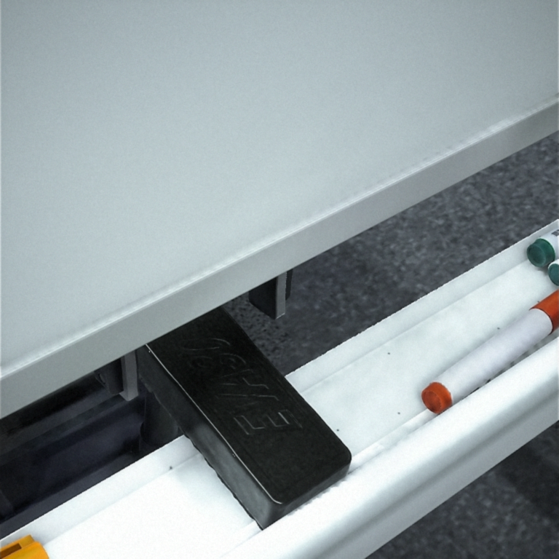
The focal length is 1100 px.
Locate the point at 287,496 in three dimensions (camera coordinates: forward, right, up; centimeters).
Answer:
(51.0, 0.4, -10.1)

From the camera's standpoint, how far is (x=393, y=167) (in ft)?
1.190

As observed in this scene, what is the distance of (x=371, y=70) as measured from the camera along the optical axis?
0.320 meters

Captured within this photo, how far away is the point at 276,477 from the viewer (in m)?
0.515

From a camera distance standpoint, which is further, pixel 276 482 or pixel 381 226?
pixel 381 226

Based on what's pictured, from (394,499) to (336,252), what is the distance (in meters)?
1.278

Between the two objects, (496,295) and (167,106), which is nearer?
(167,106)

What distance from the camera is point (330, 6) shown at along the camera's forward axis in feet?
0.949

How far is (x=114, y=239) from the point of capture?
29.2cm

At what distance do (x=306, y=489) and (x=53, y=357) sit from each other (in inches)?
9.40

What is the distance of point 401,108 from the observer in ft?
1.126

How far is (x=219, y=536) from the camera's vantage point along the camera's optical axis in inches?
20.72

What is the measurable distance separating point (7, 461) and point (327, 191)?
3.733ft

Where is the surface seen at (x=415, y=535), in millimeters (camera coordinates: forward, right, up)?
(1435, 177, -334)

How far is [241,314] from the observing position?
168.2cm

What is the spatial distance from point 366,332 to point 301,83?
1.081 ft

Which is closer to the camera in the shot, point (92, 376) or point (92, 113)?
point (92, 113)

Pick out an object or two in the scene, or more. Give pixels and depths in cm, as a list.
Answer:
- red marker (468,367): 59.2 cm
